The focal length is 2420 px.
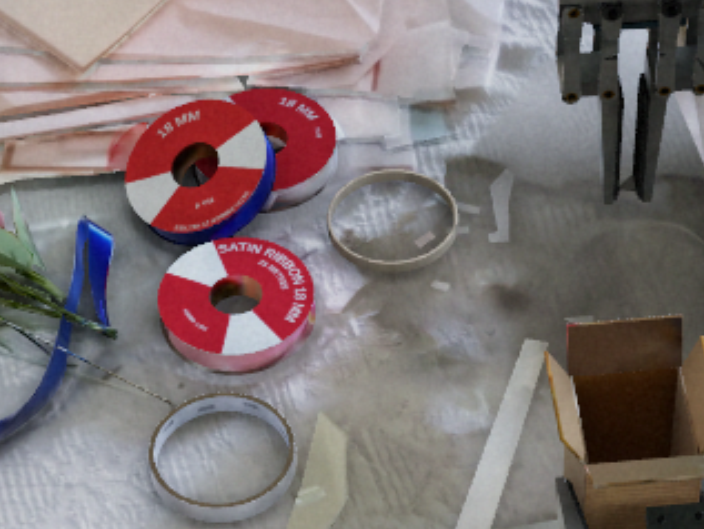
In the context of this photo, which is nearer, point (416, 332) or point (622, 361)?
point (622, 361)

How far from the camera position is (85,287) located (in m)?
1.453

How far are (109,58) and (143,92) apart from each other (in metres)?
0.033

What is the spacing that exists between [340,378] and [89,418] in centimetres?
14.6

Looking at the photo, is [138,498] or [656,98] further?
[138,498]

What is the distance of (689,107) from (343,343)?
124.8cm

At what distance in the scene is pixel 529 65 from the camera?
5.147ft

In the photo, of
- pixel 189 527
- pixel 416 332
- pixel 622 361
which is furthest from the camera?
pixel 416 332

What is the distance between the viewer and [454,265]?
1453mm

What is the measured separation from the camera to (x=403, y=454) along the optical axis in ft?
4.457

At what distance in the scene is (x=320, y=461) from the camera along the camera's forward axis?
135.5 cm

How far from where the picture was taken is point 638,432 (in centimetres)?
118.6

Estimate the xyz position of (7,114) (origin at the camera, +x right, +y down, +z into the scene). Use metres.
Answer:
(-0.219, -0.095, 1.533)

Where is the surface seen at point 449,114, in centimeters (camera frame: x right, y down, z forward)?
(6.2, -9.5, 153.6)

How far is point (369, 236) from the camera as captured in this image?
147.2 centimetres

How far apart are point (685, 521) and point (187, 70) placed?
0.622m

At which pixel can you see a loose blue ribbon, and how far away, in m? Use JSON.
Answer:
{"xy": [7, 423], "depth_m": 1.363}

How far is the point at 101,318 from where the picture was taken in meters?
1.418

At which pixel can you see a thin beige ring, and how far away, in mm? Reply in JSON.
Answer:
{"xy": [427, 181], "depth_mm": 1493}
